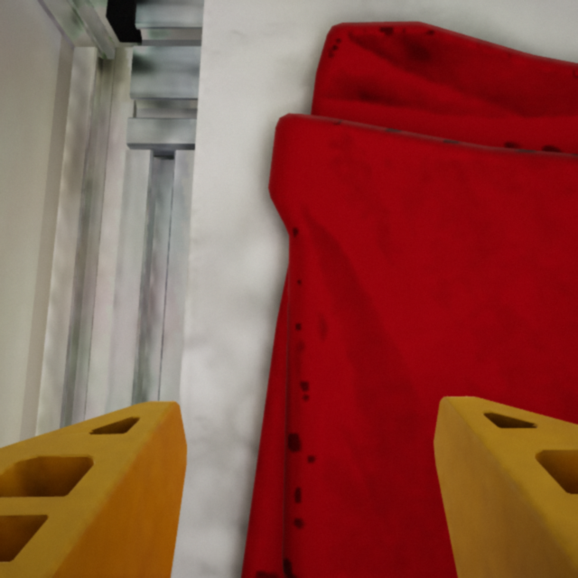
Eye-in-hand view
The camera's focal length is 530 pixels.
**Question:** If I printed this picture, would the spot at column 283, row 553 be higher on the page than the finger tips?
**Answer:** no

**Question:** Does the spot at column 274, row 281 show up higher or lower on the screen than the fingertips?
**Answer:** higher

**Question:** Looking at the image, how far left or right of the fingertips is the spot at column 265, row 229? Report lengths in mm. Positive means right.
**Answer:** -13

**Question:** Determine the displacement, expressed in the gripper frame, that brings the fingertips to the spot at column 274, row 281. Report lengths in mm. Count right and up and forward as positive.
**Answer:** [-10, -18, 77]

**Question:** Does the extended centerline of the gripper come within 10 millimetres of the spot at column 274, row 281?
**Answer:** no

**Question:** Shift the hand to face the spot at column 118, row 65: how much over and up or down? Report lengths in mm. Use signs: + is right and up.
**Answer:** [-82, 33]

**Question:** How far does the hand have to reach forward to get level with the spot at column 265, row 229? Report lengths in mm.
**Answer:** 88

